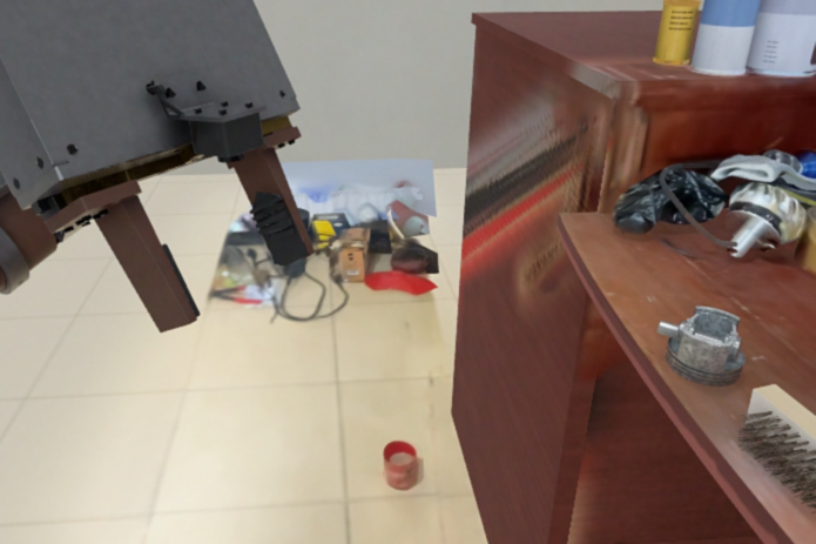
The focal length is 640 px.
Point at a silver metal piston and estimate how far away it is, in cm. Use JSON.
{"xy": [708, 351], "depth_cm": 43.6}
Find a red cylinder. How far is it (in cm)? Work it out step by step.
Pixel: (408, 474)
Edge pixels: (403, 439), (403, 490)
Size in the image = 490 - 439 = 51 px
Real size ~ 11.2 cm
Distance = focal length * real size / size in the image = 640 * 11.2 / 51 = 140.5 cm
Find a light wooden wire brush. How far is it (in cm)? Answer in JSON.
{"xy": [777, 409], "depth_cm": 38.2}
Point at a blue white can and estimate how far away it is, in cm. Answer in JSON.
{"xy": [713, 52], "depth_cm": 68.4}
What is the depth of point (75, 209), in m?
0.260
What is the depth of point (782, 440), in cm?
36.6
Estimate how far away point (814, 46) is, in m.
0.668
